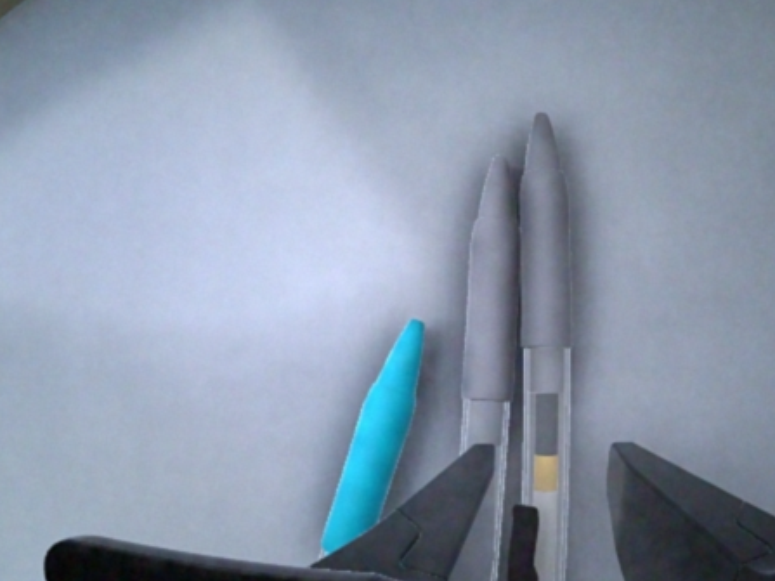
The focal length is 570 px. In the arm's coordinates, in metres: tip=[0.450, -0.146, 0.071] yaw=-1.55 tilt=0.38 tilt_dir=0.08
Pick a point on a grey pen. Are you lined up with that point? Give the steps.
Grey pen: at (545, 394)
Where the gripper would land: (546, 460)
Error right in the picture ≈ -0.001 m
Error up in the picture ≈ 0.014 m
Picture right, in the arm's axes = (cos(yaw), sin(yaw)) = (cos(-1.55), sin(-1.55)) = (0.021, -1.000)
Picture up, in the arm's axes = (-sin(yaw), cos(yaw)) = (1.000, 0.021)
Move = error right · picture right + error up · picture up = -0.001 · (0.021, -1.000) + 0.014 · (1.000, 0.021) = (0.014, 0.001) m
Target = tip + move = (0.450, -0.146) + (0.014, 0.001) = (0.464, -0.145) m
Distance to move = √(0.014² + 0.001²) = 0.014 m
Lined up (within 0.02 m)? 0.014 < 0.02, so yes
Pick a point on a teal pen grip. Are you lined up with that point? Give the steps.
Teal pen grip: at (373, 443)
Where the gripper would land: (546, 460)
Error right in the picture ≈ -0.038 m
Error up in the picture ≈ 0.004 m
Picture right, in the arm's axes = (cos(yaw), sin(yaw)) = (cos(-1.55), sin(-1.55)) = (0.021, -1.000)
Picture up, in the arm's axes = (-sin(yaw), cos(yaw)) = (1.000, 0.021)
Move = error right · picture right + error up · picture up = -0.038 · (0.021, -1.000) + 0.004 · (1.000, 0.021) = (0.003, 0.038) m
Target = tip + move = (0.450, -0.146) + (0.003, 0.038) = (0.453, -0.108) m
Distance to move = √(0.003² + 0.038²) = 0.038 m
Lined up (within 0.02 m)? 0.038 ≥ 0.02, so no
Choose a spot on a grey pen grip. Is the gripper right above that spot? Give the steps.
Grey pen grip: at (541, 295)
Where the gripper would land: (546, 460)
Error right in the picture ≈ -0.001 m
Error up in the picture ≈ 0.036 m
Picture right, in the arm's axes = (cos(yaw), sin(yaw)) = (cos(-1.55), sin(-1.55)) = (0.021, -1.000)
Picture up, in the arm's axes = (-sin(yaw), cos(yaw)) = (1.000, 0.021)
Move = error right · picture right + error up · picture up = -0.001 · (0.021, -1.000) + 0.036 · (1.000, 0.021) = (0.036, 0.002) m
Target = tip + move = (0.450, -0.146) + (0.036, 0.002) = (0.486, -0.144) m
Distance to move = √(0.036² + 0.002²) = 0.036 m
Lined up (within 0.02 m)? 0.036 ≥ 0.02, so no
